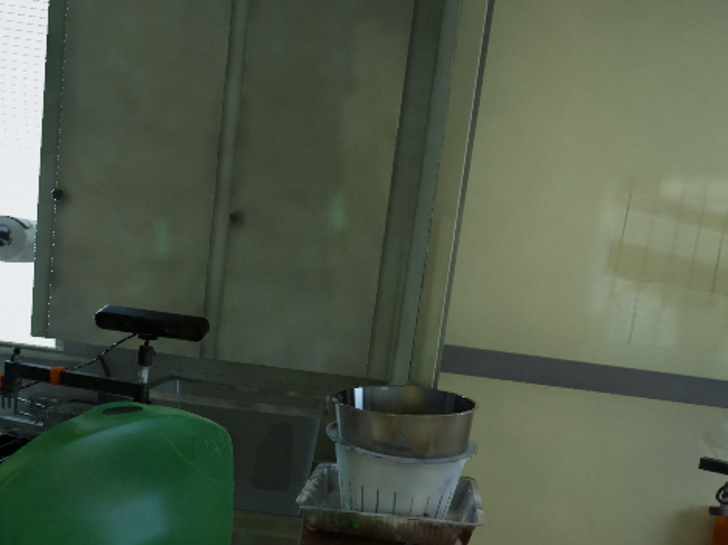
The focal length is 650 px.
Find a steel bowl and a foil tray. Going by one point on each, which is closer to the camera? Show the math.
Steel bowl: pixel (391, 432), depth ~ 100.4 cm
Foil tray: pixel (469, 510), depth ~ 112.7 cm
Compare the depths: 100.4 < 112.7
Closer to the camera: steel bowl
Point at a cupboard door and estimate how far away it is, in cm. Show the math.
Position in the image: (308, 317)
Edges: (236, 155), (391, 174)
Size in pixels = sqrt((391 - 236)**2 + (174 - 155)**2) = 156 px
Real size ~ 38.1 cm
Depth = focal length * real size / size in pixels = 650 * 38.1 / 156 = 158.8 cm
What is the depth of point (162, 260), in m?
1.610
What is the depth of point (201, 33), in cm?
153.4
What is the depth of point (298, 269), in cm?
162.0
